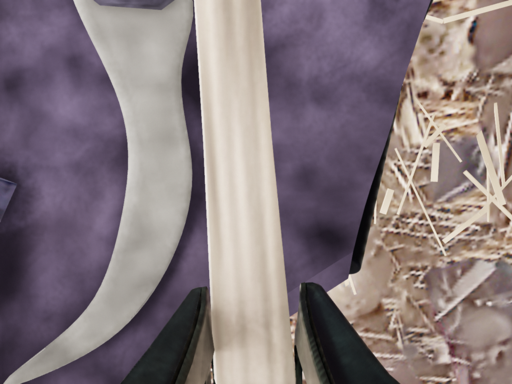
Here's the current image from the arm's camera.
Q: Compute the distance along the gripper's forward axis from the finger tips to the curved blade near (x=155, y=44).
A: 124mm
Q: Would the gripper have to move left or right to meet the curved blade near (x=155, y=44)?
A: left
